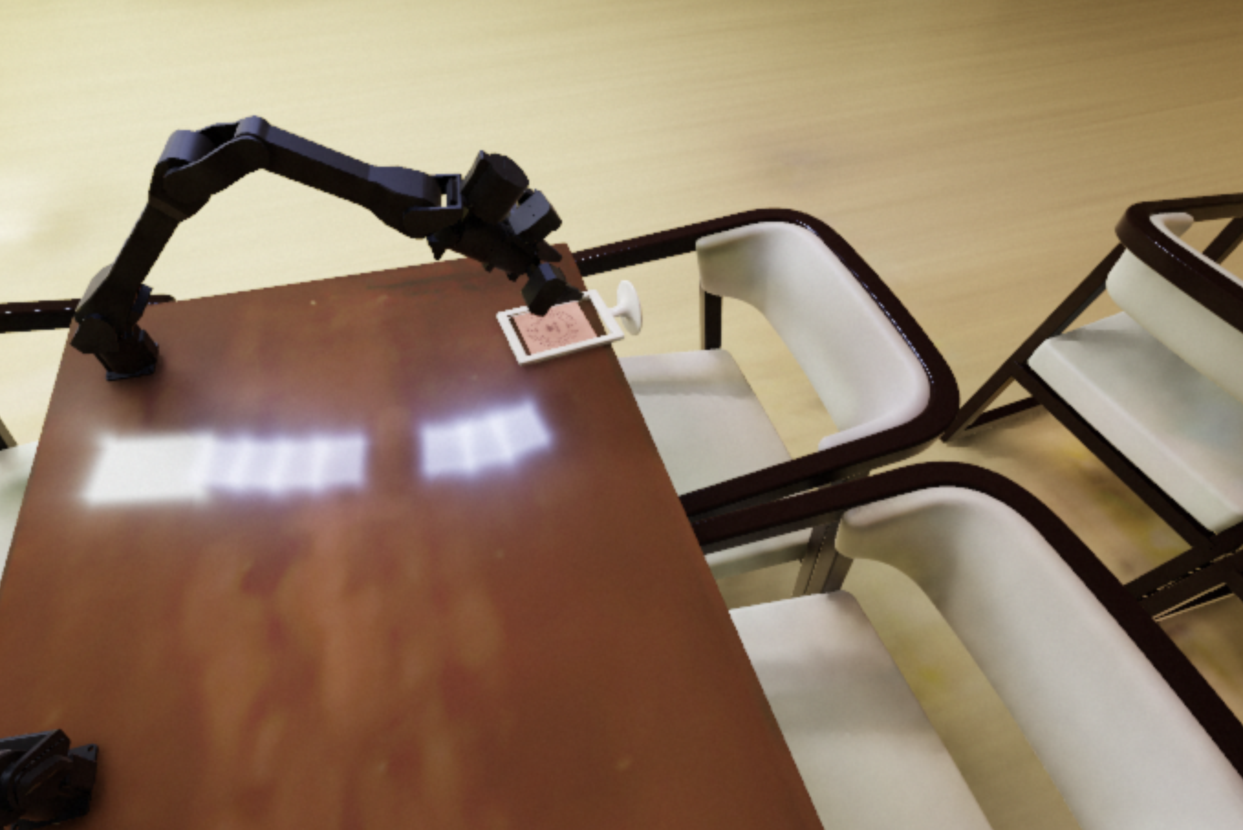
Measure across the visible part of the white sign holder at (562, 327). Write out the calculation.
Real span ≈ 21.3 cm
Edges: (507, 340), (640, 306)
Span in pixels = sqrt((640 - 507)^2 + (340 - 306)^2) = 137 px
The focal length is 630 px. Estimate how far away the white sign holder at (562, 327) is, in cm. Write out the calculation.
Depth = focal length * real span / span in pixels = 630 * 21.3 / 137 = 97.9 cm
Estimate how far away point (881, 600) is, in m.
1.541
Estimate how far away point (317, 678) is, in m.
0.669
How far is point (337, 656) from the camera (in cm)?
68.3
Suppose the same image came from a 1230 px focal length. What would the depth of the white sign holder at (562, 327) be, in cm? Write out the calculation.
Depth = focal length * real span / span in pixels = 1230 * 21.3 / 137 = 191.2 cm
